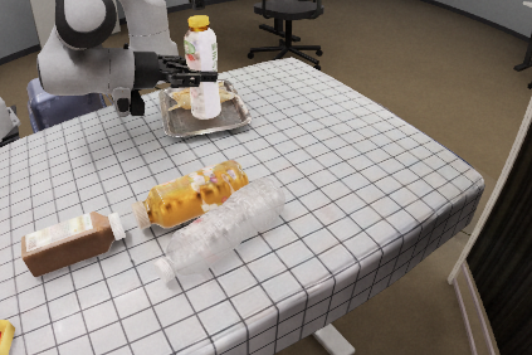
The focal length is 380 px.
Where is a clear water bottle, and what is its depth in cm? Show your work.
Position in the image: (218, 242)
Edge pixels: (212, 209), (236, 245)
Span in pixels = √((236 - 212)² + (245 - 209)²) = 43 px
Real span ≈ 6.0 cm
Depth = focal length · real span / span in pixels = 380 · 6.0 / 43 = 53.0 cm
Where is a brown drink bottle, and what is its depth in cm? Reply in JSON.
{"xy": [59, 248], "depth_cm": 49.3}
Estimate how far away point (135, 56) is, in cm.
63.9
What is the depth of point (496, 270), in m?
1.022
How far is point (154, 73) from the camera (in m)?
0.658
